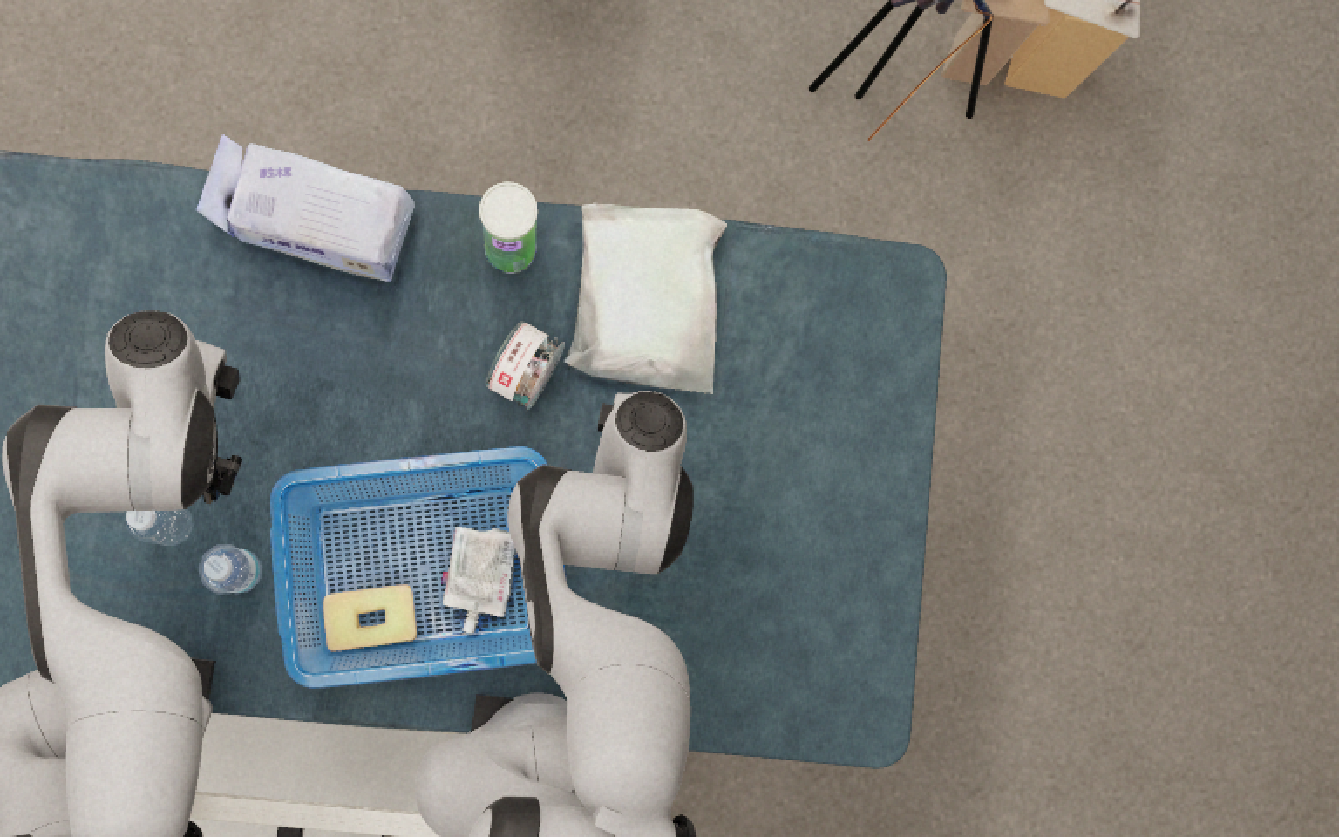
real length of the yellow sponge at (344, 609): 11 cm.
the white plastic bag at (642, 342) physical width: 18 cm.
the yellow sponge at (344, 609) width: 7 cm.
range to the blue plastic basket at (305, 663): 191 cm.
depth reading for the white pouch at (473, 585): 200 cm.
